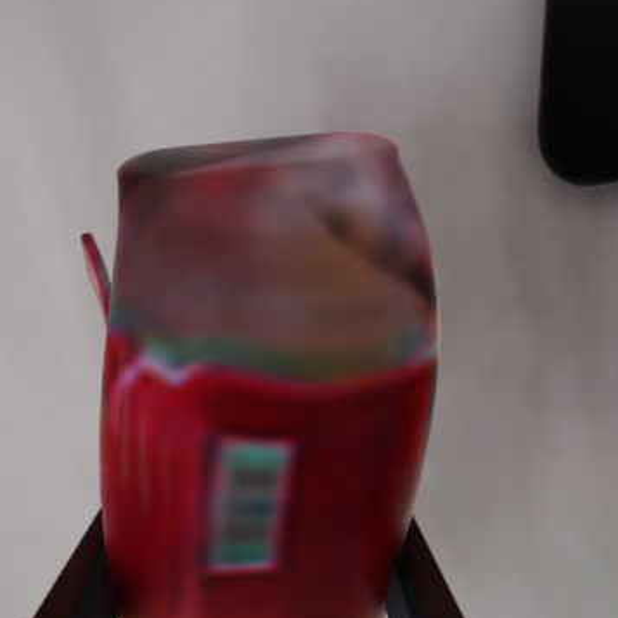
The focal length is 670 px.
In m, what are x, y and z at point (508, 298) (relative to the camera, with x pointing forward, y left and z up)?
(0.231, -0.067, 0.004)

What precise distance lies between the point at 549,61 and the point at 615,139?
25mm

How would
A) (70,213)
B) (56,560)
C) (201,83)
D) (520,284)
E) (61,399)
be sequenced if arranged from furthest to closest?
1. (56,560)
2. (61,399)
3. (70,213)
4. (201,83)
5. (520,284)

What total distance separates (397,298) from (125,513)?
7.2 cm

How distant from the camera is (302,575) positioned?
0.15m

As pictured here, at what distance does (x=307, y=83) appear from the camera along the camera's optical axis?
258 millimetres

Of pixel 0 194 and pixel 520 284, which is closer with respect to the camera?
pixel 520 284

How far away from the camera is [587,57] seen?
0.529 ft

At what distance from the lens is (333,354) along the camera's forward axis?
0.13m

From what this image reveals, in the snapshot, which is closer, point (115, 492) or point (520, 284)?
point (115, 492)

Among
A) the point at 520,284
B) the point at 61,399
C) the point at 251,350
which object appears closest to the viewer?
the point at 251,350

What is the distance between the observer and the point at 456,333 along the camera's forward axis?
0.820 ft

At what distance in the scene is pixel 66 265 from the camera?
0.46 meters

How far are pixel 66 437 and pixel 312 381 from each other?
47.8 cm

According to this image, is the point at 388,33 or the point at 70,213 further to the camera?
the point at 70,213

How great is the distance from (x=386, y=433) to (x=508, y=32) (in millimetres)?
132

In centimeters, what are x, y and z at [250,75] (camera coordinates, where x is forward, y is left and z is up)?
(27.8, 2.5, 9.9)

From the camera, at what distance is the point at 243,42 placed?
0.27 meters

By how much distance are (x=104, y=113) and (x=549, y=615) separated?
31.8cm

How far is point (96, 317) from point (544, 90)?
34.9 cm

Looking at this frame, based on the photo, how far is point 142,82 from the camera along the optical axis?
0.33 metres

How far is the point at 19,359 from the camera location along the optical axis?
1.894 feet

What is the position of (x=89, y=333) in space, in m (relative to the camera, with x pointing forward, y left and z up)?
(0.465, 0.154, -0.017)
